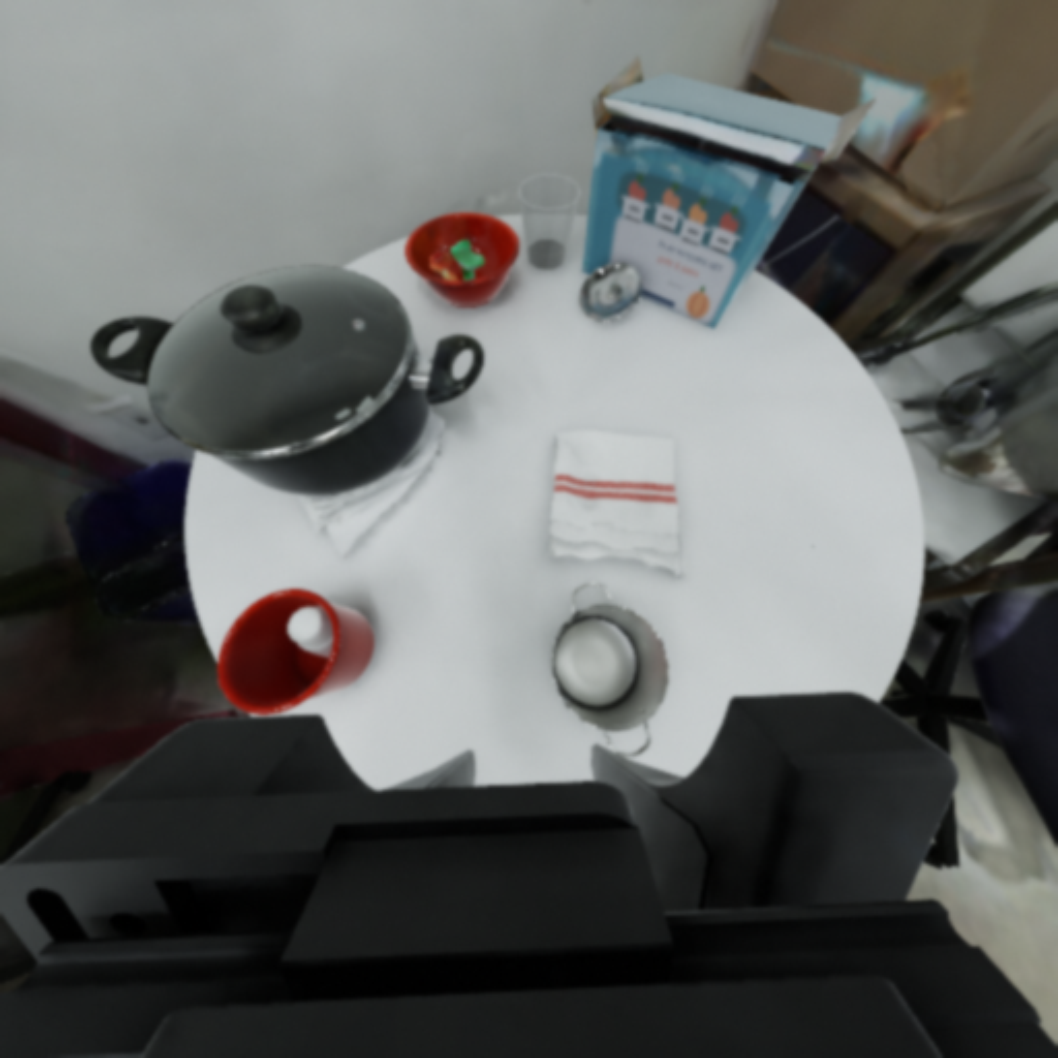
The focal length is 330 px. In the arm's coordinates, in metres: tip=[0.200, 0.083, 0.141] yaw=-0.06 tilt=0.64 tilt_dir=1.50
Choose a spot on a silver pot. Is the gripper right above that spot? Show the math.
Silver pot: at (600, 645)
Spot straight below the gripper: (530, 697)
Offset right in the image ≈ 0.072 m
Offset up in the image ≈ 0.044 m
Image right, in the arm's axes = (cos(yaw), sin(yaw)) = (cos(-0.06), sin(-0.06)) = (0.998, -0.060)
Image up, in the arm's axes = (-sin(yaw), cos(yaw)) = (0.060, 0.998)
Move = offset right × image right + offset up × image up = 0.072 × (0.998, -0.060) + 0.044 × (0.060, 0.998) = (0.074, 0.040) m
Goal = tip + move = (0.200, 0.083) + (0.074, 0.040) = (0.274, 0.123) m
Length of the move = √(0.074² + 0.040²) = 0.084 m
Lined up (within 0.02 m)? 0.084 ≥ 0.02, so no
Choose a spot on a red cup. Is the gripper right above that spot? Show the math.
Red cup: at (284, 676)
Spot straight below the gripper: (530, 697)
Offset right in the image ≈ -0.225 m
Offset up in the image ≈ 0.028 m
Image right, in the arm's axes = (cos(yaw), sin(yaw)) = (cos(-0.06), sin(-0.06)) = (0.998, -0.060)
Image up, in the arm's axes = (-sin(yaw), cos(yaw)) = (0.060, 0.998)
Move = offset right × image right + offset up × image up = -0.225 × (0.998, -0.060) + 0.028 × (0.060, 0.998) = (-0.223, 0.041) m
Goal = tip + move = (0.200, 0.083) + (-0.223, 0.041) = (-0.023, 0.124) m
Length of the move = √((-0.223)² + 0.041²) = 0.227 m
Lined up (within 0.02 m)? 0.227 ≥ 0.02, so no
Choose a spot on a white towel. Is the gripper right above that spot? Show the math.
White towel: at (627, 478)
Spot straight below the gripper: (530, 697)
Offset right in the image ≈ 0.120 m
Offset up in the image ≈ 0.227 m
Image right, in the arm's axes = (cos(yaw), sin(yaw)) = (cos(-0.06), sin(-0.06)) = (0.998, -0.060)
Image up, in the arm's axes = (-sin(yaw), cos(yaw)) = (0.060, 0.998)
Move = offset right × image right + offset up × image up = 0.120 × (0.998, -0.060) + 0.227 × (0.060, 0.998) = (0.133, 0.219) m
Goal = tip + move = (0.200, 0.083) + (0.133, 0.219) = (0.333, 0.302) m
Length of the move = √(0.133² + 0.219²) = 0.256 m
Lined up (within 0.02 m)? 0.256 ≥ 0.02, so no
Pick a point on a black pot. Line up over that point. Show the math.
Black pot: at (302, 470)
Spot straight below the gripper: (530, 697)
Offset right in the image ≈ -0.206 m
Offset up in the image ≈ 0.207 m
Image right, in the arm's axes = (cos(yaw), sin(yaw)) = (cos(-0.06), sin(-0.06)) = (0.998, -0.060)
Image up, in the arm's axes = (-sin(yaw), cos(yaw)) = (0.060, 0.998)
Move = offset right × image right + offset up × image up = -0.206 × (0.998, -0.060) + 0.207 × (0.060, 0.998) = (-0.193, 0.219) m
Goal = tip + move = (0.200, 0.083) + (-0.193, 0.219) = (0.007, 0.302) m
Length of the move = √((-0.193)² + 0.219²) = 0.292 m
Lined up before moving (within 0.02 m)? 0.292 ≥ 0.02, so no
